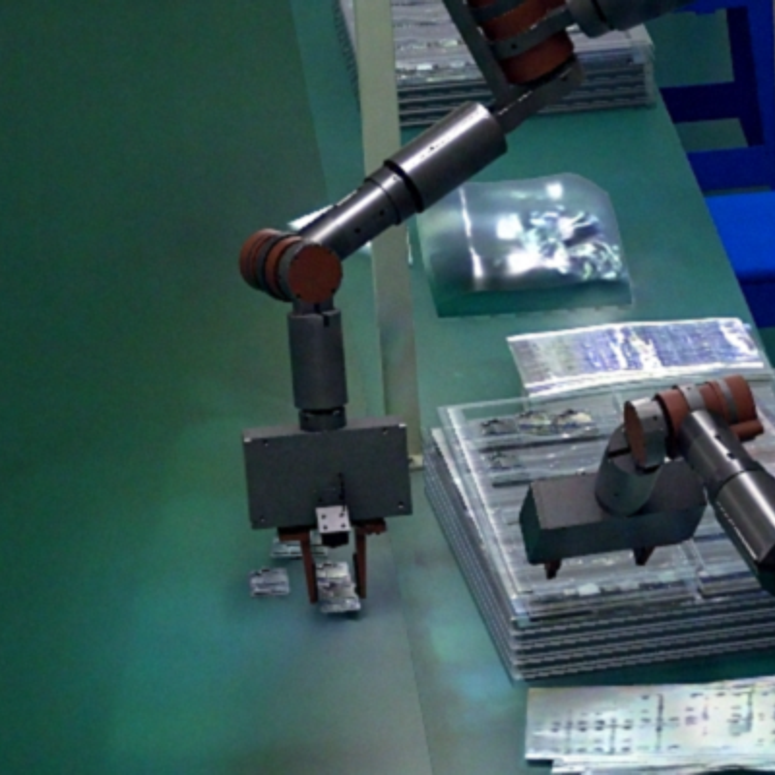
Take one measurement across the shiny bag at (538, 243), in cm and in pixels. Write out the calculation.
Real size ~ 20.9 cm
Endpoints: (422, 255), (619, 236)
Size in the image = sqrt((619 - 422)**2 + (255 - 236)**2) = 198 px
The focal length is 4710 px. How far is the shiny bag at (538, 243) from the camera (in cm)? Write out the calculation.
Depth = focal length * real size / size in the image = 4710 * 20.9 / 198 = 497.2 cm
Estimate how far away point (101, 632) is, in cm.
419.6
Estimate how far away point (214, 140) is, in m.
5.46
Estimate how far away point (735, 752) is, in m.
3.88
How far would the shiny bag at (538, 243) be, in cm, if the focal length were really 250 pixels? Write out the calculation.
Depth = focal length * real size / size in the image = 250 * 20.9 / 198 = 26.4 cm
